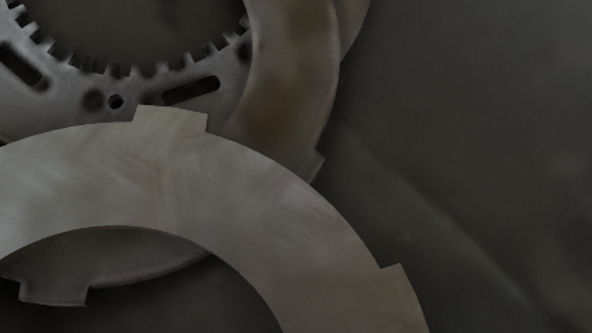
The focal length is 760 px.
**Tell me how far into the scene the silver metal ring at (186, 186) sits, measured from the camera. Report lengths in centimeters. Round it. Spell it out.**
Thirteen centimetres

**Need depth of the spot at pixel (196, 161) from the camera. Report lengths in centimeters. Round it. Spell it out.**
Thirteen centimetres

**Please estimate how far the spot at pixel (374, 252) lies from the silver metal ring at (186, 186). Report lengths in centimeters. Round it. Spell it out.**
Four centimetres

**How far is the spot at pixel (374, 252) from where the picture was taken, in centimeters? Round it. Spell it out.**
Fifteen centimetres

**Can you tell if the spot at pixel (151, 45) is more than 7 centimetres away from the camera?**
Yes

